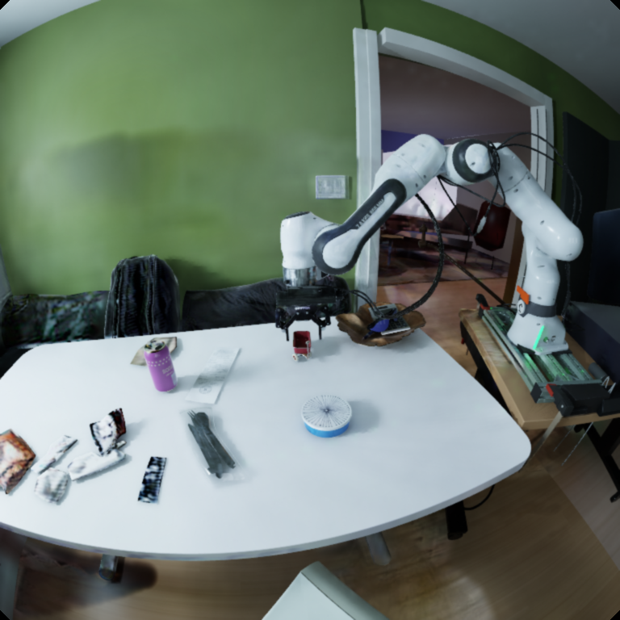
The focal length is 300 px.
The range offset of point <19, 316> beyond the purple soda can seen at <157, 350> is 47.6 cm.
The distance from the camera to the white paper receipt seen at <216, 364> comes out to 79.3 cm.
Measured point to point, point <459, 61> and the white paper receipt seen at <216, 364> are 202.9 cm apart.
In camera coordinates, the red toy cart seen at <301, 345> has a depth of 84.3 cm.
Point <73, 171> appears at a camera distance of 111.0 cm.
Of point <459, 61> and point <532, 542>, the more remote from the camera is point <459, 61>.
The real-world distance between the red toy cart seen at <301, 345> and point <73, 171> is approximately 151.9 cm.
